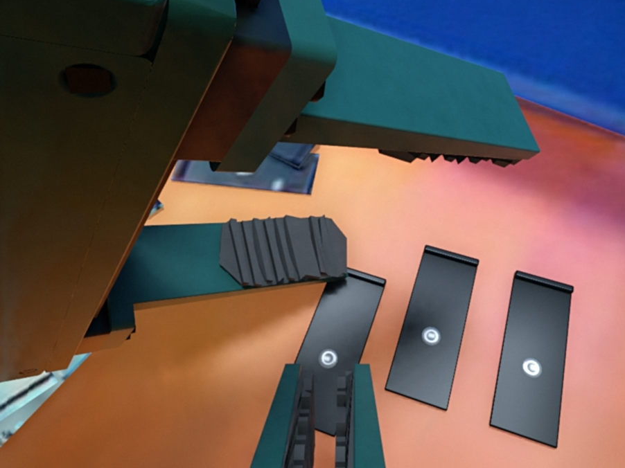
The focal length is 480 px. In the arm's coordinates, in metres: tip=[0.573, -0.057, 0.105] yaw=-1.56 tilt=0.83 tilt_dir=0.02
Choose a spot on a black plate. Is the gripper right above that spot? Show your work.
Black plate: pixel (432, 325)
Going straight down, the gripper lands at: (334, 428)
Gap right in the image ~ 0.035 m
Gap up in the image ~ 0.035 m
Image right, in the arm's axes = (cos(yaw), sin(yaw)) = (cos(-1.56), sin(-1.56)) = (0.011, -1.000)
Image up, in the arm's axes = (-sin(yaw), cos(yaw)) = (1.000, 0.011)
Move = gap right * image right + gap up * image up = 0.035 * (0.011, -1.000) + 0.035 * (1.000, 0.011) = (0.035, -0.035) m
New position = tip + move = (0.573, -0.057) + (0.035, -0.035) = (0.608, -0.092) m
Length of the move = sqrt(0.035**2 + (-0.035)**2) = 0.049 m
Lined up (within 0.02 m)? 0.049 >= 0.02, so no
